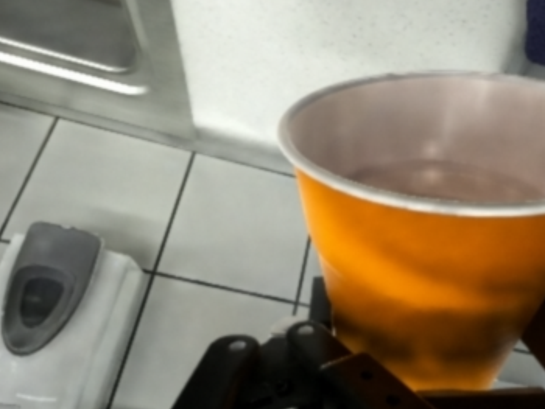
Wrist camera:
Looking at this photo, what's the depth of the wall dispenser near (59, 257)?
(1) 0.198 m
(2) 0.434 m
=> (2)
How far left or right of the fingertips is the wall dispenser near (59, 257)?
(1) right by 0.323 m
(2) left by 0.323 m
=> (2)
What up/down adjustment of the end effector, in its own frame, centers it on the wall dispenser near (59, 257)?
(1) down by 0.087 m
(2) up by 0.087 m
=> (1)
